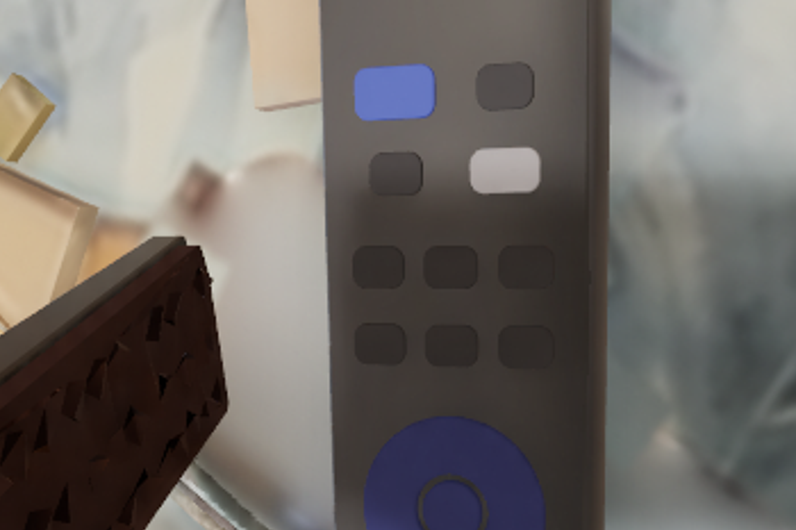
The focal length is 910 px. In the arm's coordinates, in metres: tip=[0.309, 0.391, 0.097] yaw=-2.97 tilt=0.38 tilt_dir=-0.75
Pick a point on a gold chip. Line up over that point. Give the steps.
Gold chip: pixel (7, 121)
Going straight down, the gripper lands at: (575, 310)
Offset right in the image ≈ -0.110 m
Offset up in the image ≈ 0.034 m
Image right, in the arm's axes = (cos(yaw), sin(yaw)) = (cos(-2.97), sin(-2.97)) = (-0.985, -0.171)
Image up, in the arm's axes = (-sin(yaw), cos(yaw)) = (0.171, -0.985)
Move = offset right × image right + offset up × image up = -0.110 × (-0.985, -0.171) + 0.034 × (0.171, -0.985) = (0.114, -0.015) m
Goal = tip + move = (0.309, 0.391) + (0.114, -0.015) = (0.423, 0.376) m
Distance to move = √(0.114² + (-0.015)²) = 0.115 m
Lined up before moving (within 0.02 m)? 0.115 ≥ 0.02, so no
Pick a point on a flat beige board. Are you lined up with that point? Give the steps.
Flat beige board: pixel (17, 251)
Going straight down, the gripper lands at: (575, 310)
Offset right in the image ≈ -0.108 m
Offset up in the image ≈ 0.011 m
Image right, in the arm's axes = (cos(yaw), sin(yaw)) = (cos(-2.97), sin(-2.97)) = (-0.985, -0.171)
Image up, in the arm's axes = (-sin(yaw), cos(yaw)) = (0.171, -0.985)
Move = offset right × image right + offset up × image up = -0.108 × (-0.985, -0.171) + 0.011 × (0.171, -0.985) = (0.108, 0.008) m
Goal = tip + move = (0.309, 0.391) + (0.108, 0.008) = (0.417, 0.399) m
Distance to move = √(0.108² + 0.008²) = 0.108 m
Lined up (within 0.02 m)? 0.108 ≥ 0.02, so no
